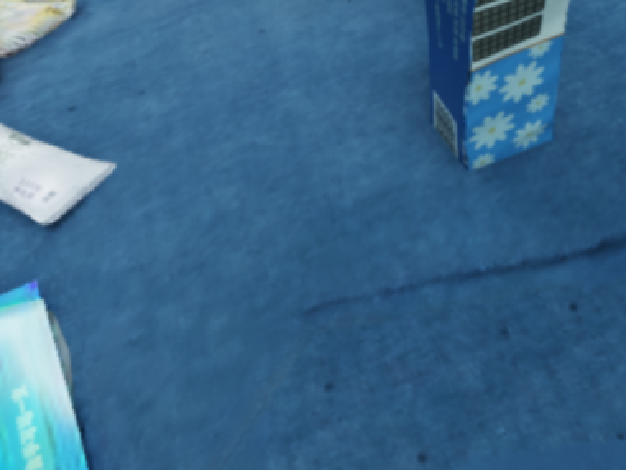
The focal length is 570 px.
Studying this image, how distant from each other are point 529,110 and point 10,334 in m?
0.287

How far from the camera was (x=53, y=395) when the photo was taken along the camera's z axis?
28.8 cm

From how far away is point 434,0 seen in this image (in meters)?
0.248

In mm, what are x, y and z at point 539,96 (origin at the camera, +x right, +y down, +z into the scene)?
(115, -71, 276)

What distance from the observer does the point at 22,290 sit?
1.079 ft

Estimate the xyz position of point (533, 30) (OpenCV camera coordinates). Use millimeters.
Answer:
(99, -92, 239)

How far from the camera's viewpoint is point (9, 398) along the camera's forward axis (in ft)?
0.948

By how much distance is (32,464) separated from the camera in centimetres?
27.2

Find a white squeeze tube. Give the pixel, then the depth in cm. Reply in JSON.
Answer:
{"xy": [25, 181], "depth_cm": 36.0}

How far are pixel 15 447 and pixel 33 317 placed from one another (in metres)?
0.063

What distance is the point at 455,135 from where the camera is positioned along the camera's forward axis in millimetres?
299

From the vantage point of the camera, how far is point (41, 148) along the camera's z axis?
37.5 cm

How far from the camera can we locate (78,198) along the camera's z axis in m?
0.356
